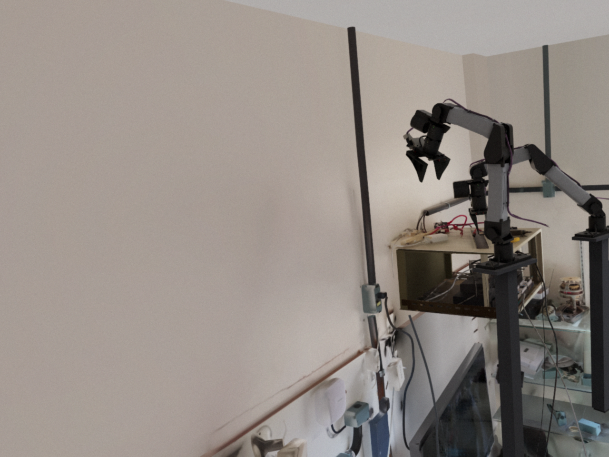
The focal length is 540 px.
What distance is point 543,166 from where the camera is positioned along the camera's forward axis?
2168 mm

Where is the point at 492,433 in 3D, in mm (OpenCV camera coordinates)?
(1013, 1108, 2933)

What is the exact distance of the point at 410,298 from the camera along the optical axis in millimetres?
2421

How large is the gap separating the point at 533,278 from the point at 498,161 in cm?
97.9

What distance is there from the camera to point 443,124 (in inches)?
76.01

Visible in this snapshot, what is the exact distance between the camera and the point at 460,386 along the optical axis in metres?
2.602

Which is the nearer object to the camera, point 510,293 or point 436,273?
point 510,293

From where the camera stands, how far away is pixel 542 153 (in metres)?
2.161

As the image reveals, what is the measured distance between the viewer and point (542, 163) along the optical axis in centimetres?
216.6

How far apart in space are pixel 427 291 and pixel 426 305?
0.320m

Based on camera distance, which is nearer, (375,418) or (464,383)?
(375,418)

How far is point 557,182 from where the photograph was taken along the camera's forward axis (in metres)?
2.185

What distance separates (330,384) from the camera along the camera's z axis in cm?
182.6

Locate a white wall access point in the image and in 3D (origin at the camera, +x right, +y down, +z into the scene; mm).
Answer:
(336, 392), at (106, 551, 1822)

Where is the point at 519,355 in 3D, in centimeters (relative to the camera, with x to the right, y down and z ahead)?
(74.8, 44.2, 189.3)

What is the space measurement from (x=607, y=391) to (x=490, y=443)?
82.6cm

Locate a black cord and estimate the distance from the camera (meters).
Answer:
[405, 442], 2.205 meters

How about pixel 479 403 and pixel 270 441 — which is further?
pixel 479 403

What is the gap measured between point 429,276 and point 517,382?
77.8 centimetres
